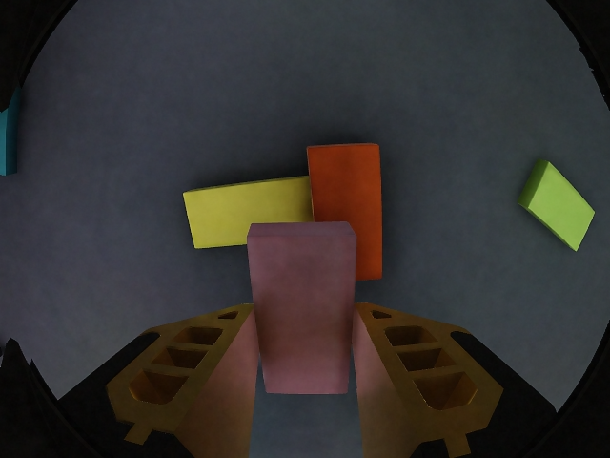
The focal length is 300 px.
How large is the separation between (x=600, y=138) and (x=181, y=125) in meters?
0.270

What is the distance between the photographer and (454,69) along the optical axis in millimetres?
128

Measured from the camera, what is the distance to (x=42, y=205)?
0.155 meters

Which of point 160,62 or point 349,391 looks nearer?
point 160,62

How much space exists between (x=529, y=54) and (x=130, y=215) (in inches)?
9.96

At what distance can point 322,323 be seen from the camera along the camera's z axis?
89 millimetres

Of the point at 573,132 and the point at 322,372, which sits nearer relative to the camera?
the point at 322,372

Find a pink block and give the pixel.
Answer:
[321,258]

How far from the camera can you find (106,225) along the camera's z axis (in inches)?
6.21

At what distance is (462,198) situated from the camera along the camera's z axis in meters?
0.148

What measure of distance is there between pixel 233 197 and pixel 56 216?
0.137 m

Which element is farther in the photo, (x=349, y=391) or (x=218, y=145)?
(x=349, y=391)

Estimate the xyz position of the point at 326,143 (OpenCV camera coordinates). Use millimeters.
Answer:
(10, -41, 142)

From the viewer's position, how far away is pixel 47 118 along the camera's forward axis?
0.449 feet

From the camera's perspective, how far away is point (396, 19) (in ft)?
0.398

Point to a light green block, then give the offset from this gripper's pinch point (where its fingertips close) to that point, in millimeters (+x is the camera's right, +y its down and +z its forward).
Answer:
(562, 220), offset (158, -34, 40)

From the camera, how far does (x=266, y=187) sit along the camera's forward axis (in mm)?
137

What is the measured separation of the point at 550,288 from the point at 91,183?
12.42 inches

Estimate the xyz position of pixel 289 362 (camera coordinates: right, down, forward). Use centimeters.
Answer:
(-0.5, 4.5, 9.5)
